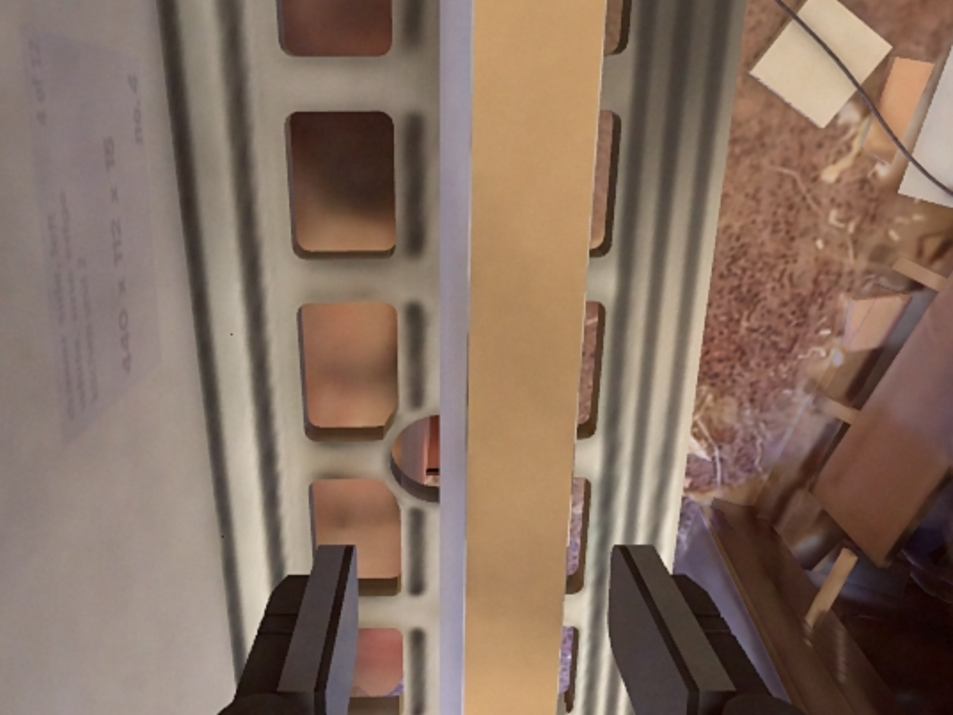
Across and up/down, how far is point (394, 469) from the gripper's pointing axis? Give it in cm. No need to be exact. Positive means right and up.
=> (-2, -3)
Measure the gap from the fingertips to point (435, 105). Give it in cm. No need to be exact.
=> 12
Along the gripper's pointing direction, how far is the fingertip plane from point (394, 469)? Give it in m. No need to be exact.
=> 0.10
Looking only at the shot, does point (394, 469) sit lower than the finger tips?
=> no
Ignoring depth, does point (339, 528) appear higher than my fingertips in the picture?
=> yes
